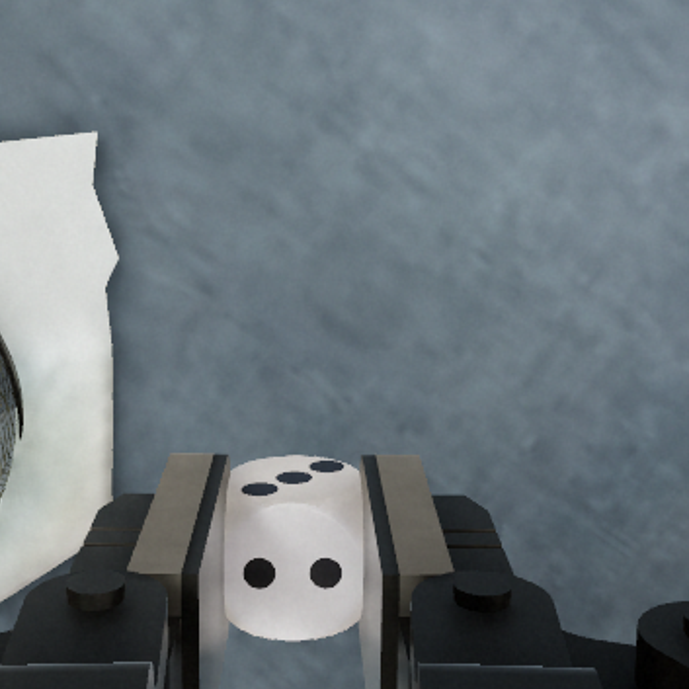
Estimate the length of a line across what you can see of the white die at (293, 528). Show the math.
True size ~ 2.2 cm
Opposite edges: (293, 455), (293, 639)
Size in pixels = 639 - 455 = 184 px
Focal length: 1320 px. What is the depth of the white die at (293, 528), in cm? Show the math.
Depth = focal length * true size / size in pixels = 1320 * 2.2 / 184 = 15.8 cm
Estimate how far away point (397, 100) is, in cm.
27.5
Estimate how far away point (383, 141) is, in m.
0.28
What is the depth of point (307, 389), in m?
0.28
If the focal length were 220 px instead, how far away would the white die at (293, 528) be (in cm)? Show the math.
Depth = focal length * true size / size in pixels = 220 * 2.2 / 184 = 2.6 cm
